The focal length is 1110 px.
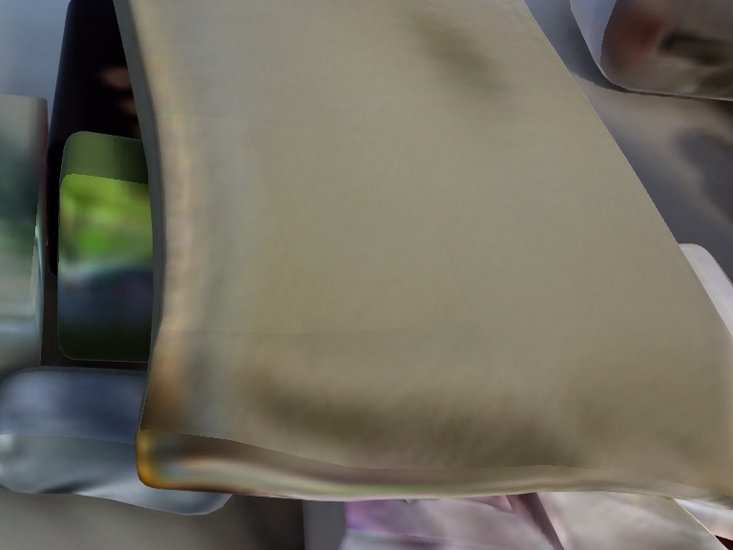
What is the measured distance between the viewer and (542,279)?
0.269 m

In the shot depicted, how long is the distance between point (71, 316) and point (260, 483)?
3.47 inches

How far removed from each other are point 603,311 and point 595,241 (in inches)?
0.92

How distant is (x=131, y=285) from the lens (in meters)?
0.271

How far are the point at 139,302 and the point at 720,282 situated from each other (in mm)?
155

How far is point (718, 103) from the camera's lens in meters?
0.450

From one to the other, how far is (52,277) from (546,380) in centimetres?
14.5

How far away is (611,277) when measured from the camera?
281 mm

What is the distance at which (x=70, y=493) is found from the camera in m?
0.254

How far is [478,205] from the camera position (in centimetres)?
27.5

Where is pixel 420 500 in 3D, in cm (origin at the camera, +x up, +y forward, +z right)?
(-4.8, 23.4, 1.1)

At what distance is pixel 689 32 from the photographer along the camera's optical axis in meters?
0.408

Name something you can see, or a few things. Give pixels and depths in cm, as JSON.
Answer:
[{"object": "beige slab", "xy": [491, 326], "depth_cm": 25.1}]

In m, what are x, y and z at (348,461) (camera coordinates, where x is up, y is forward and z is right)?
(-0.037, 0.218, -0.003)

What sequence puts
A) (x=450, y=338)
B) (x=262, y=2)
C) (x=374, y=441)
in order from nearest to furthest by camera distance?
1. (x=374, y=441)
2. (x=450, y=338)
3. (x=262, y=2)

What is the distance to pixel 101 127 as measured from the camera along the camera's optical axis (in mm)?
285

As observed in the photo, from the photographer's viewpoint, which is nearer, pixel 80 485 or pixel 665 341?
pixel 80 485

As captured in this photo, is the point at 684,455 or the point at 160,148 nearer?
the point at 160,148
